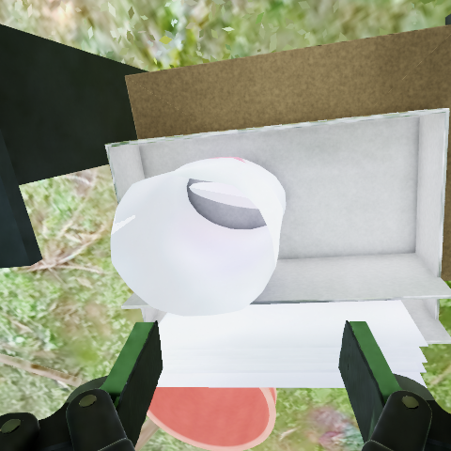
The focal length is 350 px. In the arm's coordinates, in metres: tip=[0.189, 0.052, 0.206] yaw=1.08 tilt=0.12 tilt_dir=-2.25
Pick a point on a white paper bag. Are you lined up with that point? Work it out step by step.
White paper bag: at (222, 281)
Going straight down, the gripper lands at: (277, 215)
Error right in the picture ≈ -0.034 m
Error up in the picture ≈ -0.025 m
Picture right, in the arm's axes = (cos(yaw), sin(yaw)) = (cos(1.08), sin(1.08)) = (0.471, 0.882)
Picture up, in the arm's axes = (-sin(yaw), cos(yaw)) = (-0.882, 0.471)
Move = error right × picture right + error up × picture up = -0.034 × (0.471, 0.882) + (-0.025) × (-0.882, 0.471) = (0.006, -0.042) m
Target = tip + move = (0.189, 0.052) + (0.006, -0.042) = (0.195, 0.010) m
Distance to move = √(0.006² + (-0.042)²) = 0.042 m
Lined up (within 0.02 m)? 0.042 ≥ 0.02, so no
